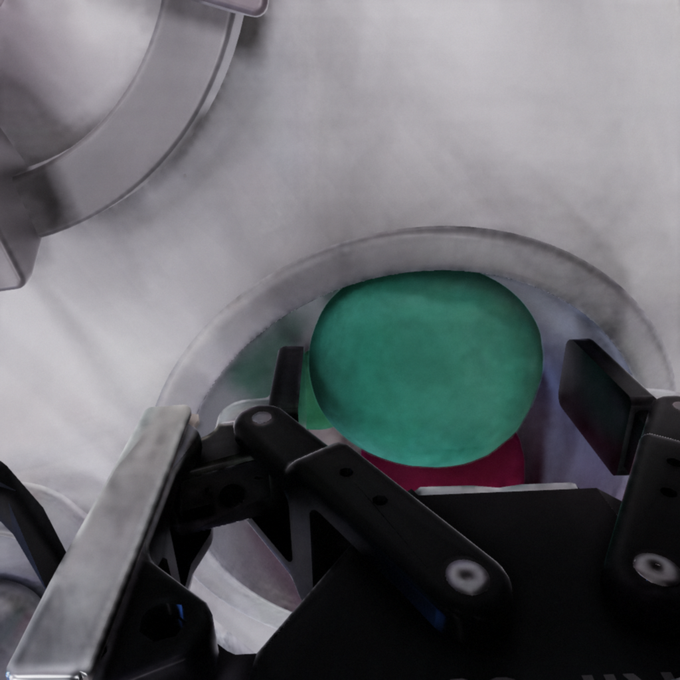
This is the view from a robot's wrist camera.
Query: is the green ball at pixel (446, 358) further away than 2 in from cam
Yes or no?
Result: Yes
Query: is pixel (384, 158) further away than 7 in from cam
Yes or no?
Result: No
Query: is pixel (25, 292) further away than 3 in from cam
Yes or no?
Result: Yes
